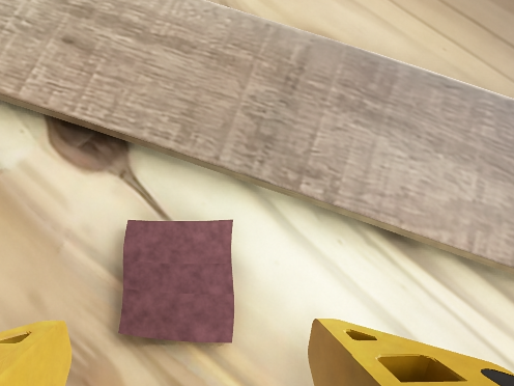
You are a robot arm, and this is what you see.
Q1. Relative to the gripper's current aim, how far over and up or down is point (231, 130), in centimetres?
A1. Right: 1.5 cm and up: 3.6 cm.

Q2. Current distance from fingertips to point (9, 52), in centimetres?
A2. 13.1 cm.

Q3. What's the left-right separation from the fingertips to point (402, 231), in centimetres?
A3. Right: 7.5 cm.

Q4. Distance the end effector must still advance to draw even with point (402, 231), in centimetres?
A4. 4.2 cm.

